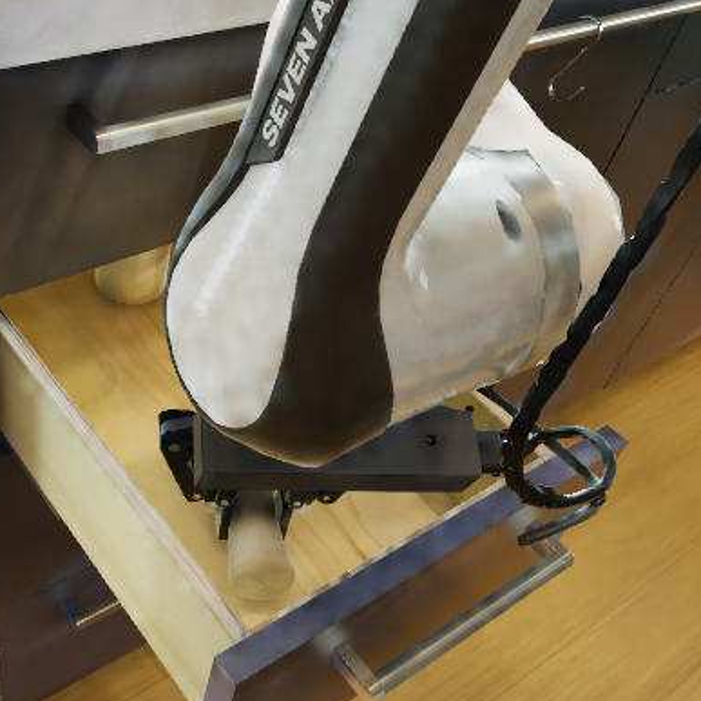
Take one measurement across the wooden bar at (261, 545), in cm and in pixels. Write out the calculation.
True span ≈ 3.5 cm
Endpoints: (228, 545), (283, 545)
Apparent span = 283 − 228 = 55 px
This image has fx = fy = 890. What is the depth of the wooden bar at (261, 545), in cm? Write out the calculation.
Depth = focal length × true span ÷ apparent span = 890 × 3.5 ÷ 55 = 56.6 cm
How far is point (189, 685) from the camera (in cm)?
54.0
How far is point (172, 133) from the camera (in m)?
0.509
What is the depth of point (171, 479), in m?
0.643
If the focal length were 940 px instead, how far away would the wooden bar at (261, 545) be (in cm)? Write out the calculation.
Depth = focal length × true span ÷ apparent span = 940 × 3.5 ÷ 55 = 59.8 cm
